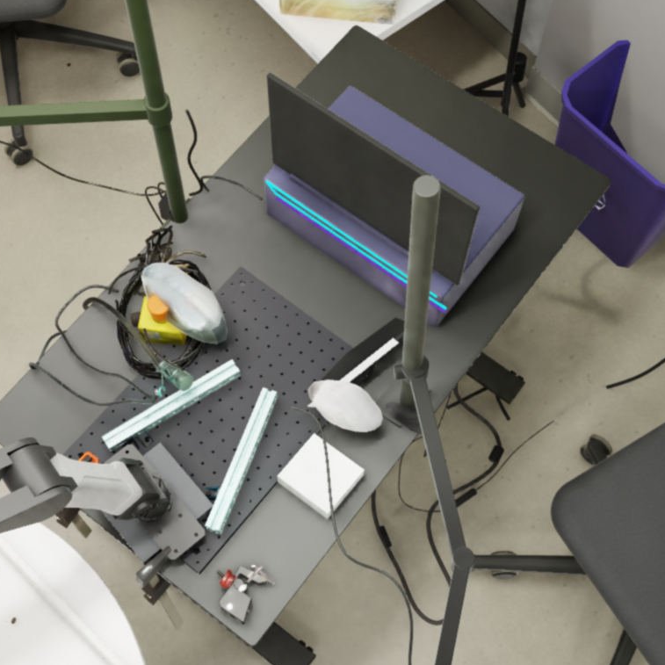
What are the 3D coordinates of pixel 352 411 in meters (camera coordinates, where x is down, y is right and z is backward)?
(0.125, 0.032, -1.719)

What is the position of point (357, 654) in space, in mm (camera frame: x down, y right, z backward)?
(726, 57, -2451)

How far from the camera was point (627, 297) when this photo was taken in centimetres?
282.4

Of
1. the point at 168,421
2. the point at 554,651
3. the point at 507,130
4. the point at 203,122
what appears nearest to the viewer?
the point at 168,421

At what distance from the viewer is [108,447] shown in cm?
177.0

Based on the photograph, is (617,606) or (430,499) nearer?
(617,606)

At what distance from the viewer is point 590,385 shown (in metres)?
2.723

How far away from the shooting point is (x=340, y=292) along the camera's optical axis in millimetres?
1924

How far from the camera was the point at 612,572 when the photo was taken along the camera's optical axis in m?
2.074

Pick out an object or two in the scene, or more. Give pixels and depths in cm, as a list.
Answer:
- emergency stop box (155, 314): 178.6 cm
- thin black panel (358, 176): 171.7 cm
- clamp (232, 596): 169.1 cm

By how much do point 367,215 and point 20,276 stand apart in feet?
4.441

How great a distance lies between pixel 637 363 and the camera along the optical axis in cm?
274.8

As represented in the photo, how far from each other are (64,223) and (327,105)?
109.0cm

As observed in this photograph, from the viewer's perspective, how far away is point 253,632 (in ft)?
5.541

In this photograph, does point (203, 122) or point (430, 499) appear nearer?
point (430, 499)

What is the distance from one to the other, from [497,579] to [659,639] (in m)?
0.547

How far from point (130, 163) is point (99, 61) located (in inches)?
14.26

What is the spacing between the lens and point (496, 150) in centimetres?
204.1
